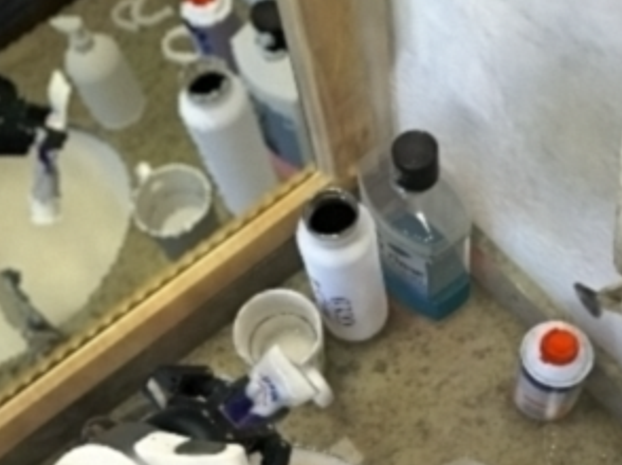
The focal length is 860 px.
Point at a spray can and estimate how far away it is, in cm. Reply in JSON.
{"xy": [546, 381], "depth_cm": 79.3}
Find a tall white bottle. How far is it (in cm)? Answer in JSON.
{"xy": [350, 318], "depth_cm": 89.8}
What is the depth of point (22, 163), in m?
0.647
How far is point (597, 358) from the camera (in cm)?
83.6
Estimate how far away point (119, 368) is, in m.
0.936
